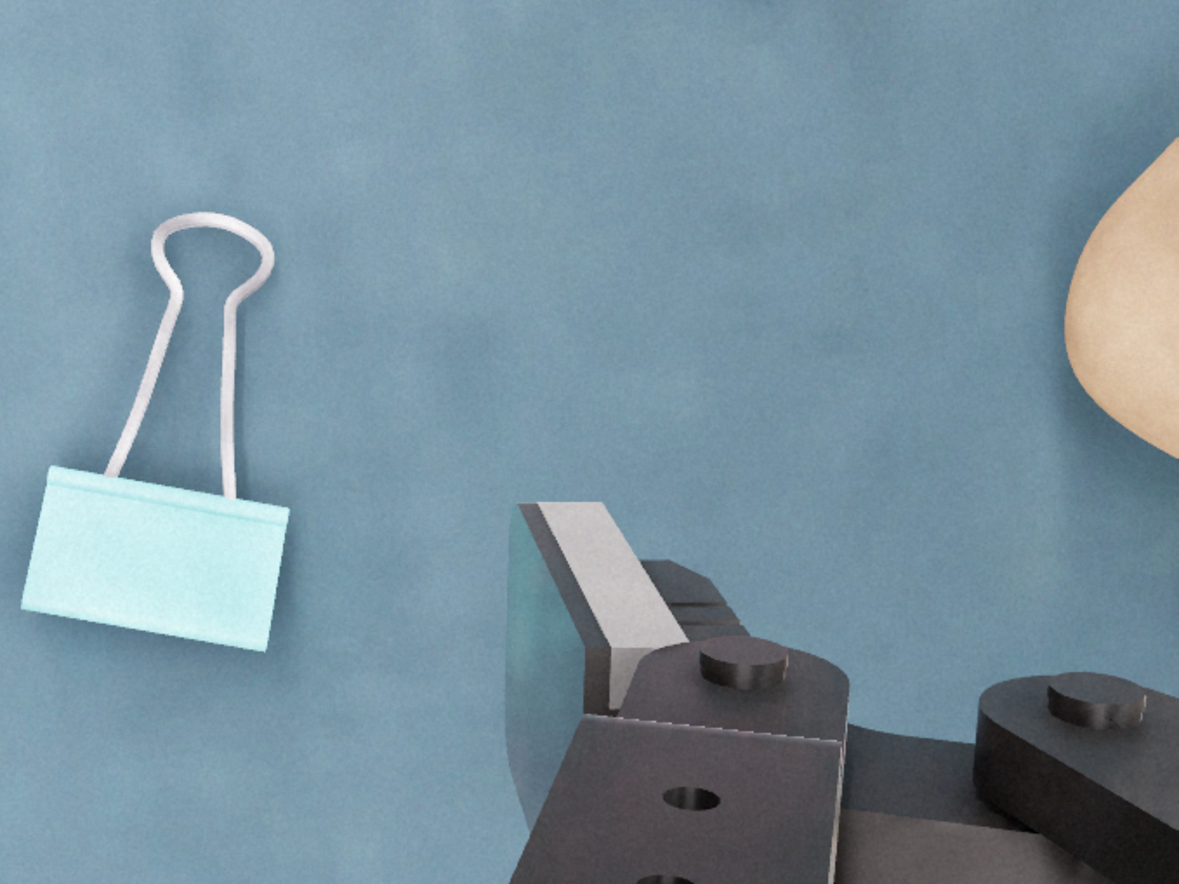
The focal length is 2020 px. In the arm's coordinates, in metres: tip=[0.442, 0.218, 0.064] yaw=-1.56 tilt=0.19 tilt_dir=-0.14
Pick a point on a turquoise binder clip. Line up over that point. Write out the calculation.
Turquoise binder clip: pixel (200, 561)
Spot straight below the gripper: (236, 523)
Gap right in the image ~ -0.005 m
Gap up in the image ~ -0.005 m
Image right, in the arm's axes = (cos(yaw), sin(yaw)) = (cos(-1.56), sin(-1.56)) = (0.011, -1.000)
Image up, in the arm's axes = (-sin(yaw), cos(yaw)) = (1.000, 0.011)
Move = gap right * image right + gap up * image up = -0.005 * (0.011, -1.000) + (-0.005) * (1.000, 0.011) = (-0.005, 0.005) m
Target = tip + move = (0.442, 0.218) + (-0.005, 0.005) = (0.437, 0.223) m
Distance to move = sqrt((-0.005)**2 + 0.005**2) = 0.007 m
Already lined up (within 0.02 m)? 0.007 < 0.02, so yes
